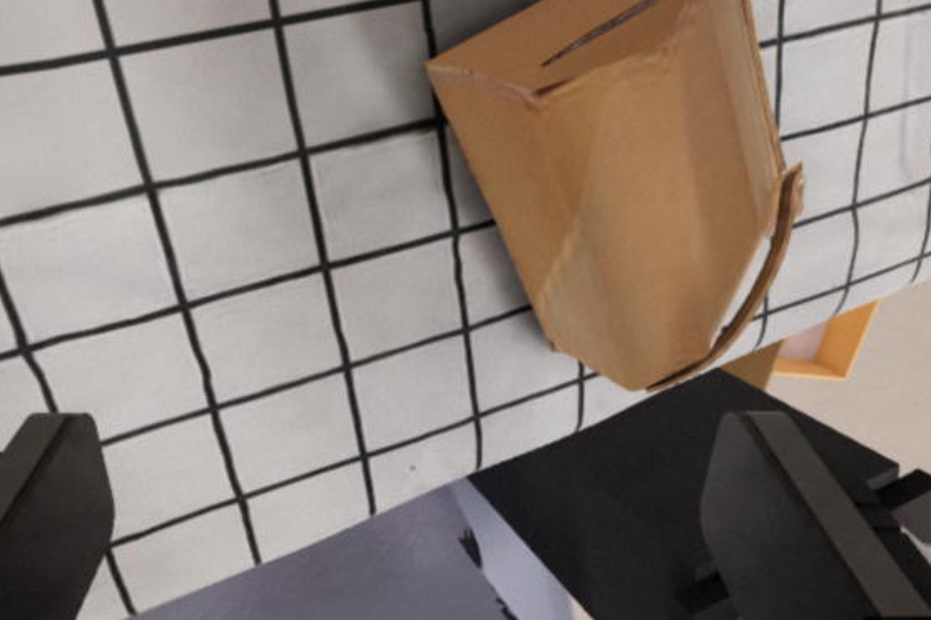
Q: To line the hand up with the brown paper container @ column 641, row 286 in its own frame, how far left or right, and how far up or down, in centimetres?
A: The sideways and vertical offset from the gripper's axis to the brown paper container @ column 641, row 286 is 7.2 centimetres to the right and 3.5 centimetres down.
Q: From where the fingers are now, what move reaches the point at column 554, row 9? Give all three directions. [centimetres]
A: I'd say 4.6 centimetres to the right, 3.8 centimetres up and 17.0 centimetres forward.
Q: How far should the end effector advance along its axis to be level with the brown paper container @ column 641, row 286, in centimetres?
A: Around 12.5 centimetres to go.
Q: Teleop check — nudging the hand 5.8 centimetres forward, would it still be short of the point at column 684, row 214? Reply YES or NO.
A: YES.
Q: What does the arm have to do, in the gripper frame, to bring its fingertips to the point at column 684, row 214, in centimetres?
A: Using the gripper's own axes, the move from the fingertips to the point at column 684, row 214 is 7.9 centimetres to the right, 1.0 centimetres down and 12.1 centimetres forward.
